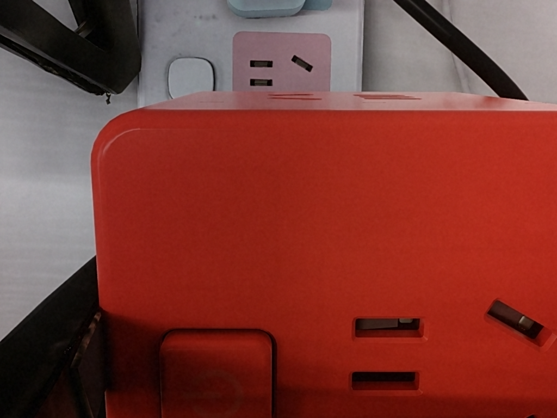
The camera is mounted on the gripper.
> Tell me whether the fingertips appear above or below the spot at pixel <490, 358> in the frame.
Above
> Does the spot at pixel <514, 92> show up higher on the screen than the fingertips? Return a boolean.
True
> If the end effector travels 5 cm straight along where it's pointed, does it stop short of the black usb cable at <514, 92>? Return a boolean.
False
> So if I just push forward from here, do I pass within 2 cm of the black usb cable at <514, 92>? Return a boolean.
False
